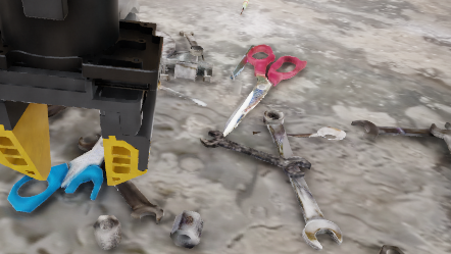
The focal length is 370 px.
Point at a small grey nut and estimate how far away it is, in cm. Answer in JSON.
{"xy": [107, 241], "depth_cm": 26.6}
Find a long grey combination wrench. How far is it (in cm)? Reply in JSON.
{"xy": [311, 211], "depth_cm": 30.2}
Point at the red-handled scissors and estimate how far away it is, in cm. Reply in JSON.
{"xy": [259, 70], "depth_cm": 46.5}
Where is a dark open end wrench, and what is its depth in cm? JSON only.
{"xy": [286, 164], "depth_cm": 33.7}
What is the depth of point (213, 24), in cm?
59.3
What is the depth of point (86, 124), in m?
0.38
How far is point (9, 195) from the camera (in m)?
0.30
